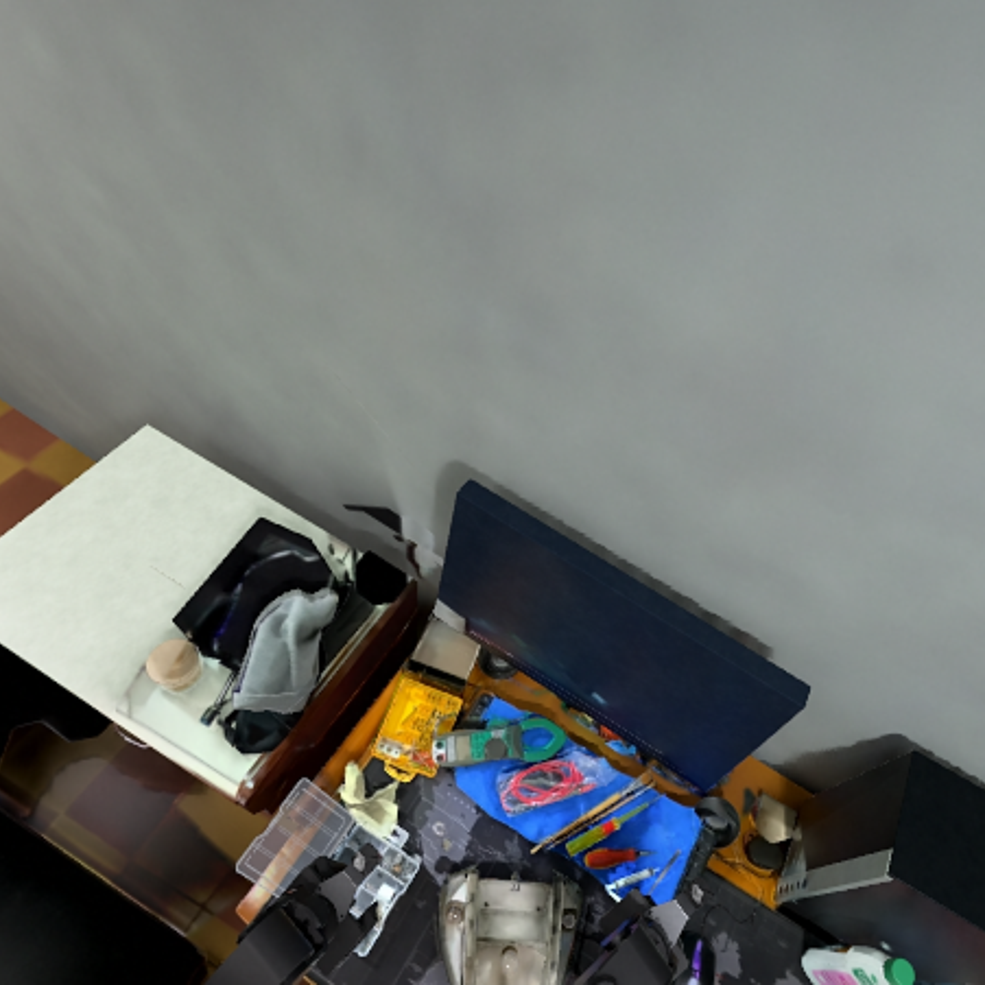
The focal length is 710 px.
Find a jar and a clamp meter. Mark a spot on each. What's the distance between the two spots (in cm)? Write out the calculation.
Jar: pixel (182, 658), depth ≈ 108.1 cm
Clamp meter: pixel (451, 748), depth ≈ 110.2 cm
Offset in the image plane ≈ 43.2 cm
Depth offset = 110.2 − 108.1 = 2.1 cm
Total distance = √(offset in the image plane² + depth offset²) = √(43.2² + 2.1²) = 43.3 cm
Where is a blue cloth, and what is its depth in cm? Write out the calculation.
Pixel: (673, 833)
Edges: (601, 882), (665, 795)
Size in pixels = √((665 − 601)² + (882 − 795)²) = 108 px
Real size ≈ 15.8 cm
Distance from the camera = focal length × real size / size in pixels = 710 × 15.8 / 108 = 103.9 cm
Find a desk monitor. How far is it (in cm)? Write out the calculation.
Pixel: (686, 721)
Edges: (445, 548), (762, 742)
Size in pixels = √((762 − 445)² + (742 − 548)²) = 372 px
Real size ≈ 51.6 cm
Distance from the camera = focal length × real size / size in pixels = 710 × 51.6 / 372 = 98.5 cm
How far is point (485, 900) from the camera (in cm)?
101.0
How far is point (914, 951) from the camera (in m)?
0.977
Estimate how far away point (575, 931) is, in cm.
101.8
